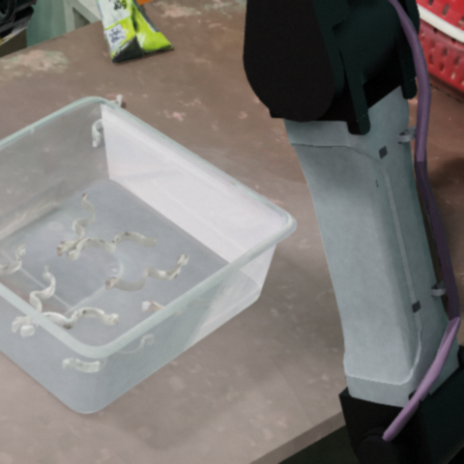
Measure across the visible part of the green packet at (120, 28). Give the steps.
Physical size ≈ 3.0 cm
Edge pixels: (104, 32), (133, 25)
Apparent size = √((133 − 104)² + (32 − 25)²) = 30 px
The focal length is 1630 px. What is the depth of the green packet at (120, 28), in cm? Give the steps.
Depth = focal length × physical size / apparent size = 1630 × 3.0 / 30 = 163.0 cm
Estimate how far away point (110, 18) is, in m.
1.57
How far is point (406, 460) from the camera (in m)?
1.01
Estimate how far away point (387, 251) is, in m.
0.97
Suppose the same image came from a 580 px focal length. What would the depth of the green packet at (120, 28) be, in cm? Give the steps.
Depth = focal length × physical size / apparent size = 580 × 3.0 / 30 = 58.0 cm
